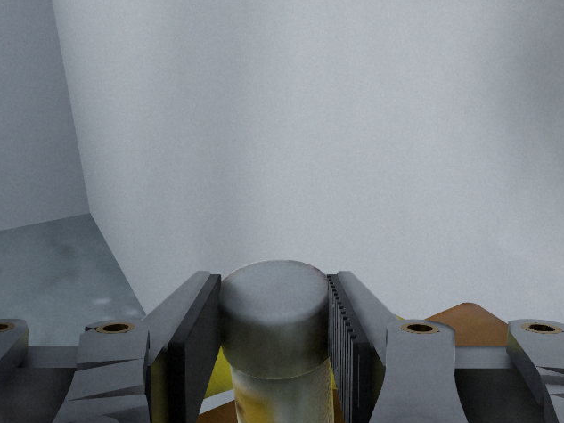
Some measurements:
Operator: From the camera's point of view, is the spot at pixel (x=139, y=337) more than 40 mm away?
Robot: Yes
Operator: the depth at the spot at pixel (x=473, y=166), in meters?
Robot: About 0.37 m
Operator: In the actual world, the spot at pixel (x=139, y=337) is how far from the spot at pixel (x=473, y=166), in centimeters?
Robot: About 32 cm
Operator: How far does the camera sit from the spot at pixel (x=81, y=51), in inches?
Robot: About 62 in
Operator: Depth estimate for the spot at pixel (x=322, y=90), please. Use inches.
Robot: About 20 in
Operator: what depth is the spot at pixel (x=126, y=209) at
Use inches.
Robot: About 59 in
